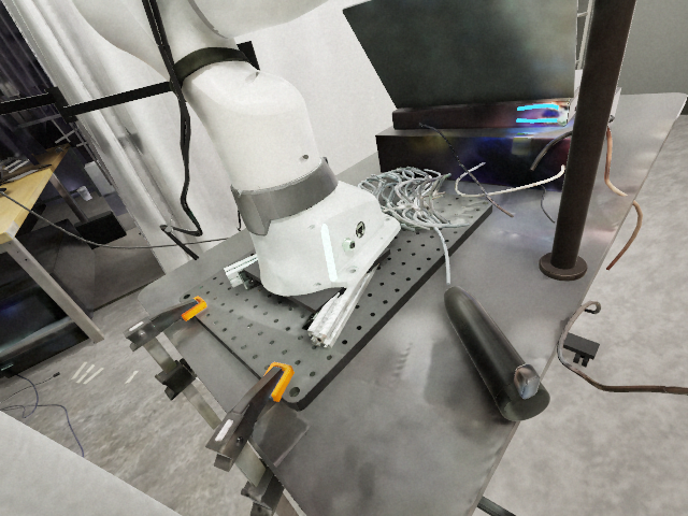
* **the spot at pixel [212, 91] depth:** 30.0 centimetres
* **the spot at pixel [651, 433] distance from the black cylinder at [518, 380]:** 122.0 centimetres
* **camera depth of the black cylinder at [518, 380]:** 25.5 centimetres
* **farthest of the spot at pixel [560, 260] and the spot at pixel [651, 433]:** The spot at pixel [651, 433]
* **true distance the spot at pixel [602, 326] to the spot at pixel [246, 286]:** 154.0 centimetres
